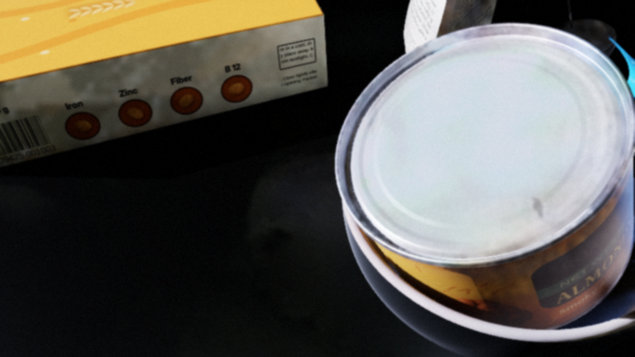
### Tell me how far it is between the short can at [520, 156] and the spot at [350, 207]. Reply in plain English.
About 5.1 cm.

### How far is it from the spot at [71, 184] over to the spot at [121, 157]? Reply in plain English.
About 2.9 cm, straight-line.

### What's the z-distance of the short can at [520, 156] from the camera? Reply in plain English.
It's roughly 15.7 cm from the lens.

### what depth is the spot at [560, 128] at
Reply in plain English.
15.6 cm.

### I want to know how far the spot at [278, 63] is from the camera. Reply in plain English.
Roughly 30.4 cm.

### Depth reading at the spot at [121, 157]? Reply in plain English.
Approximately 30.1 cm.

